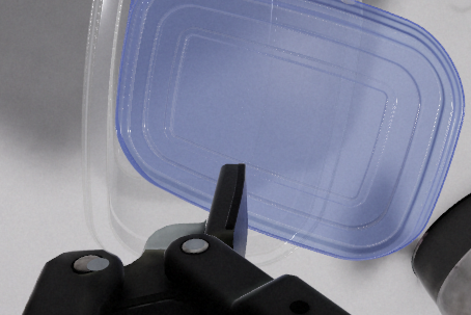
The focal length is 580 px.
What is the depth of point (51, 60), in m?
0.28
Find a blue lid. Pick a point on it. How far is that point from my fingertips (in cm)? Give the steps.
Where the fingertips would meet: pixel (395, 176), depth ≈ 17.0 cm
Blue lid: pixel (365, 110), depth ≈ 25.4 cm
Ahead = object depth − fingertip depth = 25.4 − 17.0 = 8.4 cm
Right of the fingertips ≈ 0.1 cm
Down from the fingertips ≈ -2.3 cm
Straight-line distance = √(ahead² + right² + down²) = √(8.4² + 0.1² + (-2.3)²) = 8.7 cm
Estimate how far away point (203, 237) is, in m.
0.11
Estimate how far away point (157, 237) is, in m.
0.12
